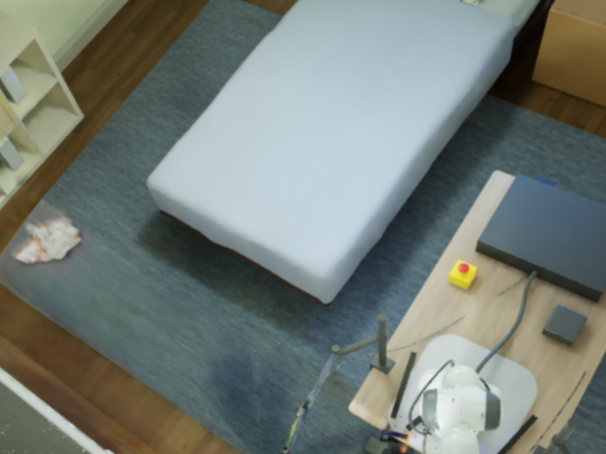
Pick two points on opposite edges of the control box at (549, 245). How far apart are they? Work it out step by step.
Actual size ≈ 36.7 cm
Opposite edges: (536, 277), (572, 193)
Size in the image = √((572 - 536)² + (277 - 193)²) = 91 px
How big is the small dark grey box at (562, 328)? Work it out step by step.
Actual size ≈ 12.7 cm
Opposite edges: (556, 340), (572, 309)
Size in the image = √((572 - 556)² + (340 - 309)²) = 35 px
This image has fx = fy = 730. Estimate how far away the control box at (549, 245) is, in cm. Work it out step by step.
Depth = focal length · actual size / size in the image = 730 · 36.7 / 91 = 294.4 cm
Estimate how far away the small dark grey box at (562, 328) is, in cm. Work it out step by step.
Depth = focal length · actual size / size in the image = 730 · 12.7 / 35 = 264.9 cm
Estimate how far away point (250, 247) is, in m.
3.518
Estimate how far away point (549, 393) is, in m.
2.638
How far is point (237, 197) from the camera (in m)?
3.551
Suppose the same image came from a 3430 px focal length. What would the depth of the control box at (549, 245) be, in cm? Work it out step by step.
Depth = focal length · actual size / size in the image = 3430 · 36.7 / 91 = 1383.3 cm
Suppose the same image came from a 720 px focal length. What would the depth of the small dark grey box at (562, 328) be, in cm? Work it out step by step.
Depth = focal length · actual size / size in the image = 720 · 12.7 / 35 = 261.3 cm
